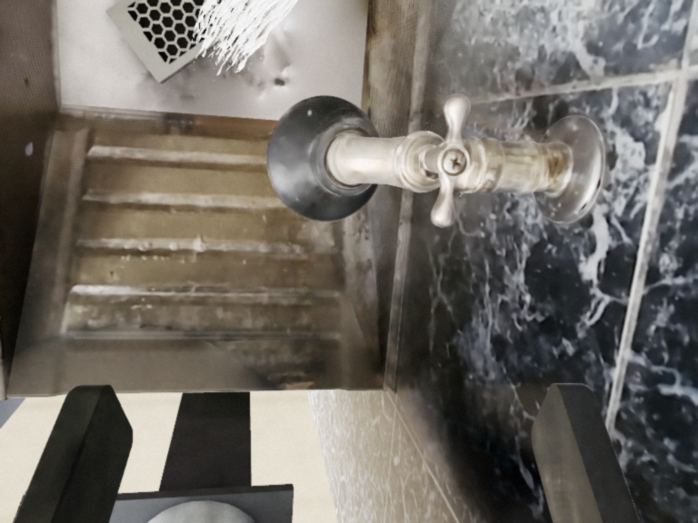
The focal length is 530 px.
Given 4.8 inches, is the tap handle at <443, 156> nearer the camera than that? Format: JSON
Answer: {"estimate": false}
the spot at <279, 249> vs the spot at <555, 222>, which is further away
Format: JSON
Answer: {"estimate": "spot at <279, 249>"}
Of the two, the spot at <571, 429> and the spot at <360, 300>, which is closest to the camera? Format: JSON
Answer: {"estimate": "spot at <571, 429>"}
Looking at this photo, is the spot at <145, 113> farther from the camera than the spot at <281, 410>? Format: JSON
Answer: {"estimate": false}
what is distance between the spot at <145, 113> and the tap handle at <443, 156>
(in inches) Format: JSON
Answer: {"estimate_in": 21.1}
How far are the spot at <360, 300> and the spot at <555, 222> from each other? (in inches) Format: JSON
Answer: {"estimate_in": 14.4}
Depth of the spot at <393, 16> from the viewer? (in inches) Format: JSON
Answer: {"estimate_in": 23.6}
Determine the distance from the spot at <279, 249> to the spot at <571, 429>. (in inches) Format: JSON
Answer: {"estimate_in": 22.6}
